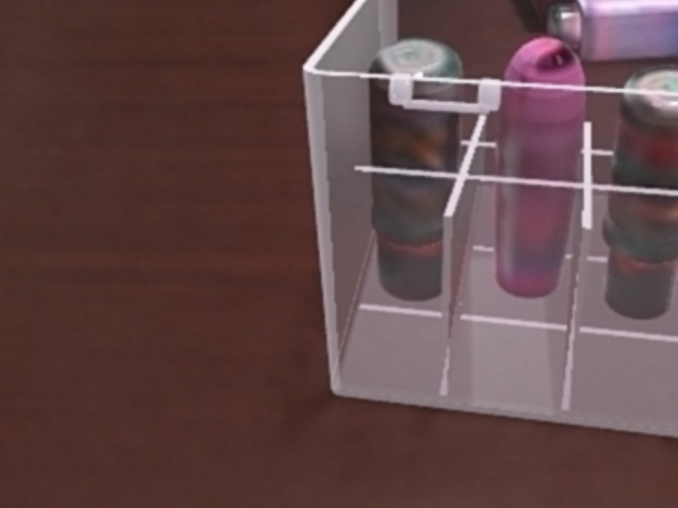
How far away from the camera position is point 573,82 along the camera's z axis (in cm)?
27.0

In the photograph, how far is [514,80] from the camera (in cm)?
27.3

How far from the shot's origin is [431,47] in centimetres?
27.6

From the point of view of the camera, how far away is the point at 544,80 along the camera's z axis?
10.56 inches
